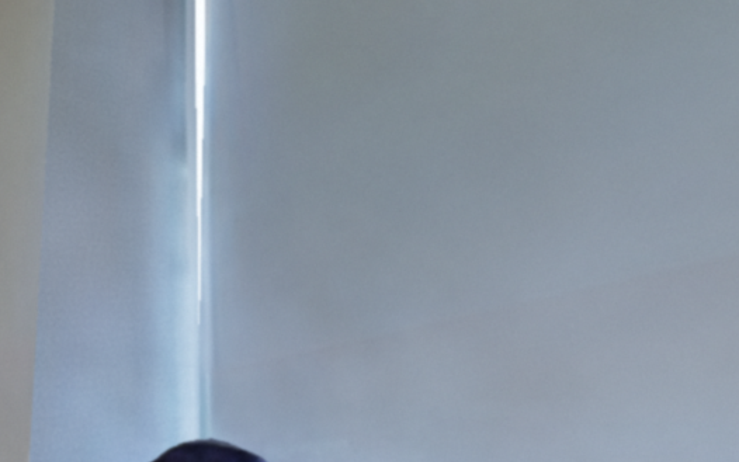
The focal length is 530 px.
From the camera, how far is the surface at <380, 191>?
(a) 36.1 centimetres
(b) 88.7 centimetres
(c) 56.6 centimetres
b
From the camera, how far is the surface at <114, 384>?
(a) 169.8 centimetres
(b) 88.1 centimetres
b
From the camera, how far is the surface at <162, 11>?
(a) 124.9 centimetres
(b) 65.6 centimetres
a
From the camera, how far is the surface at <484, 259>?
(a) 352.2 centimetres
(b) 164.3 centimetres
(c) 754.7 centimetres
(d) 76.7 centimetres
d
